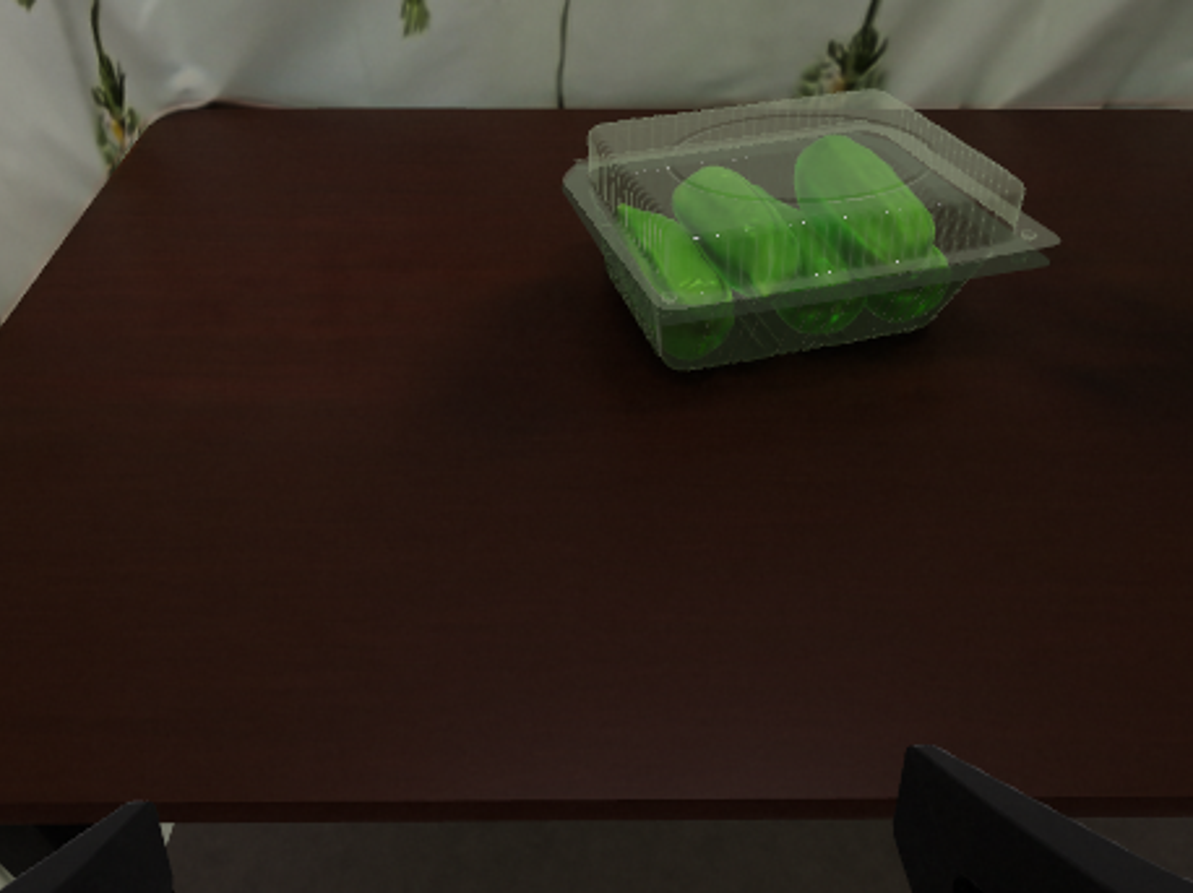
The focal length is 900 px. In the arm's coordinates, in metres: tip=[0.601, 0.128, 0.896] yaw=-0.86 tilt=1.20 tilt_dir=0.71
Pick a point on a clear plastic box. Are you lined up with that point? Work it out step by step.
Clear plastic box: pixel (678, 222)
Spot straight below the gripper: below the image
Offset right in the image ≈ 0.080 m
Offset up in the image ≈ 0.338 m
Image right, in the arm's axes = (cos(yaw), sin(yaw)) = (cos(-0.86), sin(-0.86)) = (0.652, -0.758)
Image up, in the arm's axes = (-sin(yaw), cos(yaw)) = (0.758, 0.652)
Move = offset right × image right + offset up × image up = 0.080 × (0.652, -0.758) + 0.338 × (0.758, 0.652) = (0.308, 0.160) m
Target = tip + move = (0.601, 0.128) + (0.308, 0.160) = (0.909, 0.288) m
Length of the move = √(0.308² + 0.160²) = 0.347 m
Lined up (within 0.02 m)? 0.347 ≥ 0.02, so no
